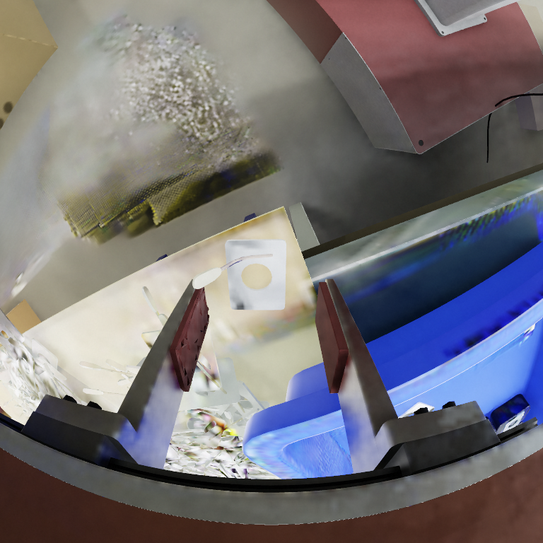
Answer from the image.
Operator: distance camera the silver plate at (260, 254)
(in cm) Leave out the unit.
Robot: 13.0
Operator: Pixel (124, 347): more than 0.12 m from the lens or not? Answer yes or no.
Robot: Yes
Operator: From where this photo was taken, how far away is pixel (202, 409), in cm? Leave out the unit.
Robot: 16.6
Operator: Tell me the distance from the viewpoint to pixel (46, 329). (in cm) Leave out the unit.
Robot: 15.9
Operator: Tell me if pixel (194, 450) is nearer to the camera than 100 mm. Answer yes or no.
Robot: No
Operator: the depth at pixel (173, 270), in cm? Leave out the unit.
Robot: 13.6
